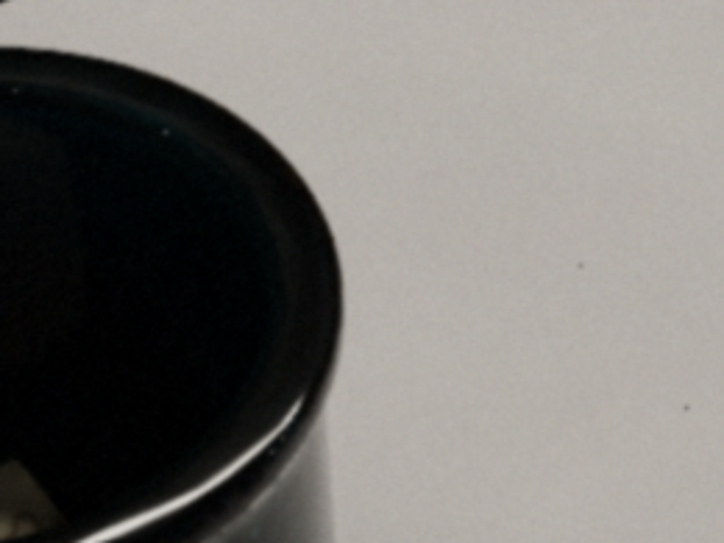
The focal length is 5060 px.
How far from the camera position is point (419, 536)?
74.6cm

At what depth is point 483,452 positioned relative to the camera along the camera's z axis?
29.83 inches

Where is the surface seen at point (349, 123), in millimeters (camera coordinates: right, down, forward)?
(-2, -24, 812)

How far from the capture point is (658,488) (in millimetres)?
751

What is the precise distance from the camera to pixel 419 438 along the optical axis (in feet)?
2.495

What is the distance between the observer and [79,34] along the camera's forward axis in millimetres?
831

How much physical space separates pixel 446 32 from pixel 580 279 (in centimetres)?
6.3

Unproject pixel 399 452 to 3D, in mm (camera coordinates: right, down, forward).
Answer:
(6, 27, 759)

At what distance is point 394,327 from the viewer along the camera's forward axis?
77.8 cm

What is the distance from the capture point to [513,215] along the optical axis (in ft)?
2.607

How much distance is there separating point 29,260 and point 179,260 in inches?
1.01

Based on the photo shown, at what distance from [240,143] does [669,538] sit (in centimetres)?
10.9

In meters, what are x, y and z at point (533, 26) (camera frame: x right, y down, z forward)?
(0.028, -0.040, 0.827)

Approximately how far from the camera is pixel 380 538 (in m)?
0.746

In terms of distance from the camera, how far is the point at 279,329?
0.646 m
